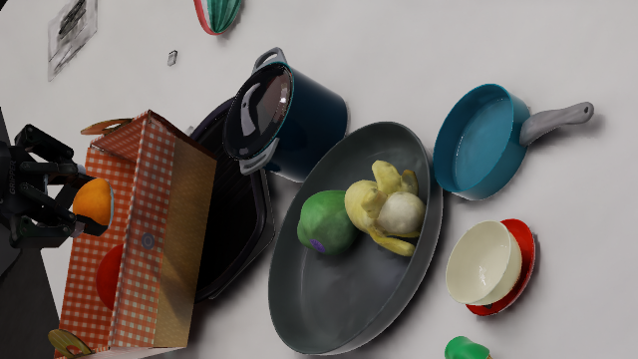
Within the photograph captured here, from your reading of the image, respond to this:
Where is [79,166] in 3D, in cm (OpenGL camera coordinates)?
(-25.2, 1.4, -219.9)

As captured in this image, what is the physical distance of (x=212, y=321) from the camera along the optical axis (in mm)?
2306

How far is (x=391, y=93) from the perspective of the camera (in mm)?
2198

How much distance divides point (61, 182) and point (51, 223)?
0.192 feet

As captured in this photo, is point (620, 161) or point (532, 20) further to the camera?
point (532, 20)

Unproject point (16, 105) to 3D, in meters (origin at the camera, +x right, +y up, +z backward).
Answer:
(-0.429, 0.105, -2.969)

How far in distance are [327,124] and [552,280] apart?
16.95 inches

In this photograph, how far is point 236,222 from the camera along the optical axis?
234.2cm

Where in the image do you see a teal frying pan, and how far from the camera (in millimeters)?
(465, 163), 2036 millimeters

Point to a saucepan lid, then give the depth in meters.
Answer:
(263,94), 2.225 meters

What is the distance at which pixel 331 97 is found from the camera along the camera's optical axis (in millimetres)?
2237

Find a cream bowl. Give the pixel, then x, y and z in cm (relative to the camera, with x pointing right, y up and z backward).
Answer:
[485, 272], at (15.3, -8.5, -192.0)

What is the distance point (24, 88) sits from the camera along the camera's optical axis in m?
2.97

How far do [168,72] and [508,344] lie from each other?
877 mm

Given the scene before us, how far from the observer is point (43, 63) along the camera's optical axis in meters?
2.95

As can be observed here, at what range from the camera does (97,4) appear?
9.447 ft

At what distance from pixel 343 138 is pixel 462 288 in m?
0.36

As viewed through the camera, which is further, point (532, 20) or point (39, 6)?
point (39, 6)

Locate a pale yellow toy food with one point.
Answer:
[393, 190]

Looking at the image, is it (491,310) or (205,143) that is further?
(205,143)

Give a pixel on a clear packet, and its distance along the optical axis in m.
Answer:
[72,34], 2.904 m

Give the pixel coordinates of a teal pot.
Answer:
(312,135)

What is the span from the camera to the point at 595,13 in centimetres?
196.9
